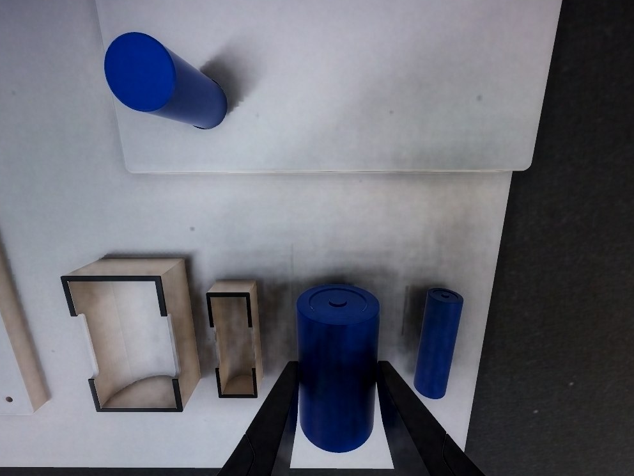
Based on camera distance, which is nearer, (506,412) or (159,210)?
(159,210)

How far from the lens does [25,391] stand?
139 millimetres

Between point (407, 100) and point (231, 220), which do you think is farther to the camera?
point (231, 220)

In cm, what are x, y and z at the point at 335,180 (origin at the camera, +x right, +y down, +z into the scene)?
(0.8, -2.4, 11.8)

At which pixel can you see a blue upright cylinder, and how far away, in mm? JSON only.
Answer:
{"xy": [177, 91], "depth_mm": 66}

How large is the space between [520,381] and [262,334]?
14.0 centimetres

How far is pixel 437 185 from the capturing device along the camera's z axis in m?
0.118

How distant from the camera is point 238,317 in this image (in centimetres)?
13.6

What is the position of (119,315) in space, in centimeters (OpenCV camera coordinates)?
(-9.2, 3.6, 13.1)

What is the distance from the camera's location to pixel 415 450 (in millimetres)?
78

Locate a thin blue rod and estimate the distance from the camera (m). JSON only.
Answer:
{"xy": [443, 307], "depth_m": 0.118}

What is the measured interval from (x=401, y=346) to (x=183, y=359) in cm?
10.3

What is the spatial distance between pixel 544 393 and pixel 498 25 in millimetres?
179

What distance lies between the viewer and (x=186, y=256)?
0.421ft

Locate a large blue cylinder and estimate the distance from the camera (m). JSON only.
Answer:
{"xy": [326, 353], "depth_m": 0.100}

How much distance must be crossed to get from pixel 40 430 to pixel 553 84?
11.94 inches

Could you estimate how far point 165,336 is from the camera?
0.452 feet

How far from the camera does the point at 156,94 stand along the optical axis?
0.064m

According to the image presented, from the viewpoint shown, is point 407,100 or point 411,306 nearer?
point 407,100

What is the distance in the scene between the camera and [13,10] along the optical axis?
0.338 feet
